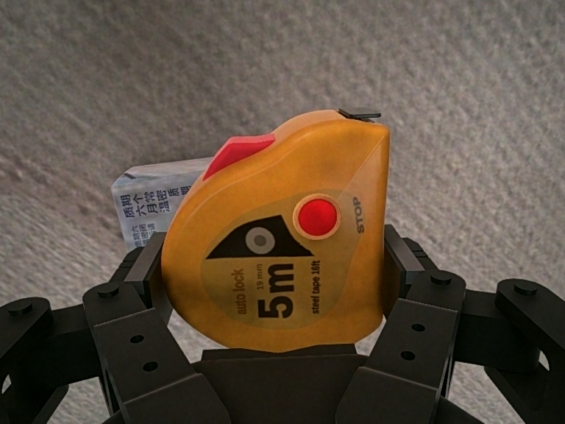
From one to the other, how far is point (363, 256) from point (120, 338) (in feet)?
0.225

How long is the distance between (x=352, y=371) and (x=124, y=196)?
4.91 inches

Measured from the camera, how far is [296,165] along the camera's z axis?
11.5cm

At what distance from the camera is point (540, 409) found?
3.63 inches

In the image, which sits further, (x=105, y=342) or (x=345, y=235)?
(x=345, y=235)

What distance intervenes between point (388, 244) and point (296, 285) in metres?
0.031

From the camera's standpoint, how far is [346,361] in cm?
8.4

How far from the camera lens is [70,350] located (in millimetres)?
103

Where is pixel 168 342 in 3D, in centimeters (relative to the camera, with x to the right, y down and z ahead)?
(-2.1, 2.4, 8.1)

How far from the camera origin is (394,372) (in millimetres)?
72

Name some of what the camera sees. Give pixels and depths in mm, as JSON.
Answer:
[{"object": "yellow tape measure", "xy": [290, 271], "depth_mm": 126}]

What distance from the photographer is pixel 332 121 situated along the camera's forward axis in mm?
116

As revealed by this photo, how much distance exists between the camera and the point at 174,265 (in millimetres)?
123

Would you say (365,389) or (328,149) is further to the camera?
(328,149)

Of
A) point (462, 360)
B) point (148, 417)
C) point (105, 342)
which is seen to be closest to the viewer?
point (148, 417)

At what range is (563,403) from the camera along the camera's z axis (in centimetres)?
8.5

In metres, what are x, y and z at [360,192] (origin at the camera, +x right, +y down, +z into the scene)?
(0.021, -0.005, 0.118)
